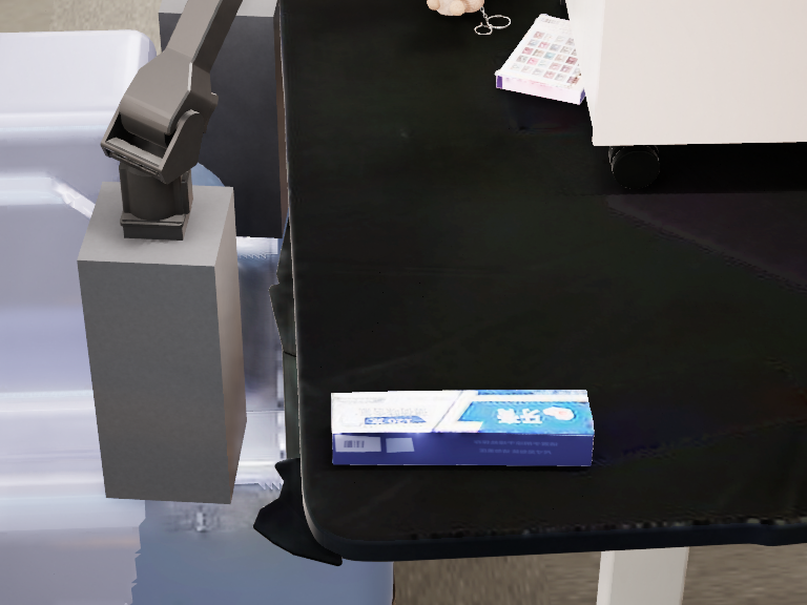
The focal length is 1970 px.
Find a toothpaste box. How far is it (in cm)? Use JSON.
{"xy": [442, 442], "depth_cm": 173.2}
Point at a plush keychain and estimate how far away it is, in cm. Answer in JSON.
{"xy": [443, 8], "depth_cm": 235.1}
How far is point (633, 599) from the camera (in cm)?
200.4
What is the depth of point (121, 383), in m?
2.09
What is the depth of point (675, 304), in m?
1.93
